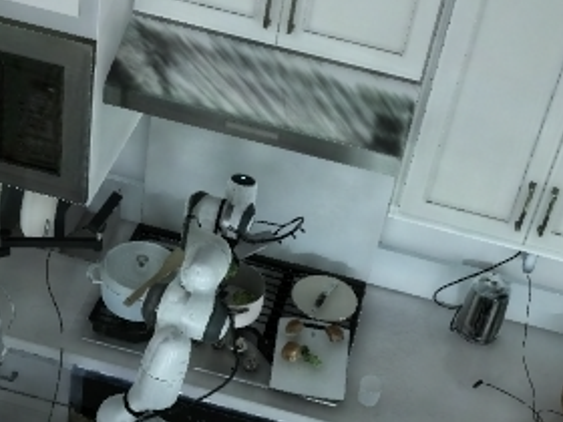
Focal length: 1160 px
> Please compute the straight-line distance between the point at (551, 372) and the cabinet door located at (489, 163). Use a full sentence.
A straight line from the point at (551, 372) to the cabinet door located at (489, 163) would be 0.85 m long.
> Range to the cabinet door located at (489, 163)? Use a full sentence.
The distance between the lens and the cabinet door located at (489, 163) is 3.01 m.
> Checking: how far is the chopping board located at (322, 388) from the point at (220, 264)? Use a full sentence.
The chopping board located at (322, 388) and the point at (220, 264) sit about 0.61 m from each other.
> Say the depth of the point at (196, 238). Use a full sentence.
Measured from the camera, the point at (196, 238) is 2.91 m away.
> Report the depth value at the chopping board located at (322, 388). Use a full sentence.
The distance between the camera and the chopping board located at (322, 388) comes out to 3.24 m.
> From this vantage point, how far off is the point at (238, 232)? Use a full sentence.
From the lens, the point at (238, 232) is about 3.09 m away.
